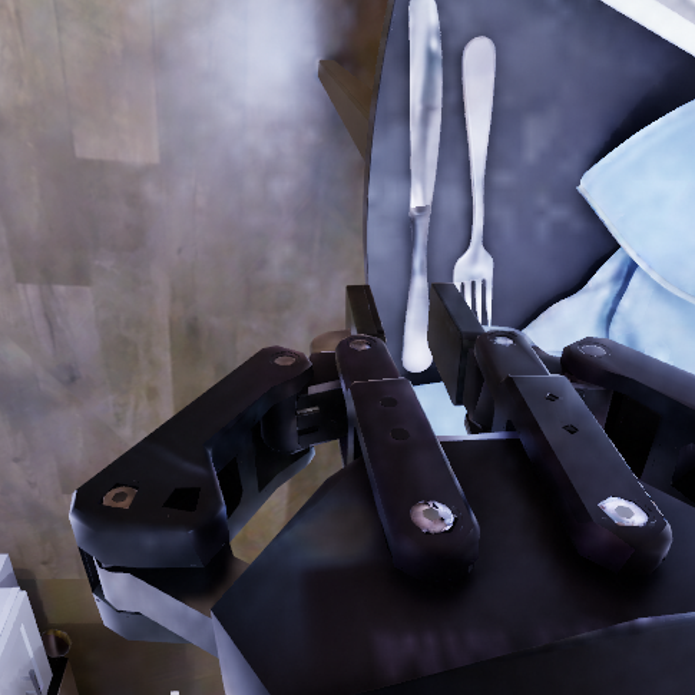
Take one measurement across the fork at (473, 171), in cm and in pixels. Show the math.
True span ~ 13.3 cm
Endpoints: (472, 280), (476, 37)
Apparent span = sqrt((476 - 472)**2 + (280 - 37)**2) = 243 px
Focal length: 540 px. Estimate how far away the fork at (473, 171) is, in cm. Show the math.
Depth = focal length * true span / apparent span = 540 * 13.3 / 243 = 29.6 cm
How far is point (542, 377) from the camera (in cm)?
10.2
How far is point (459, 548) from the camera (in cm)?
6.8
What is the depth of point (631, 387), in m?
0.11
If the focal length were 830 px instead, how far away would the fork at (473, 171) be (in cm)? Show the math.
Depth = focal length * true span / apparent span = 830 * 13.3 / 243 = 45.4 cm
